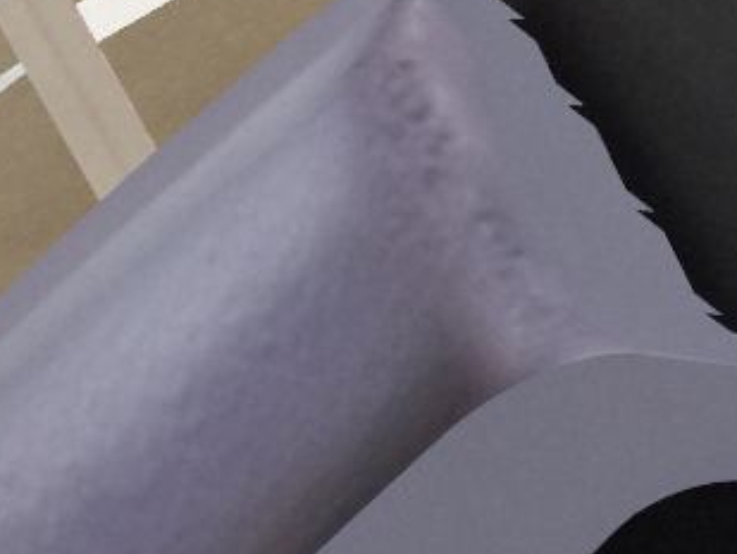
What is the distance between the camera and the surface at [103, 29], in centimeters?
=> 240
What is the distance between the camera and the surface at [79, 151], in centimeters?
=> 245
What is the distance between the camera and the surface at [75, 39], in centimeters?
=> 240
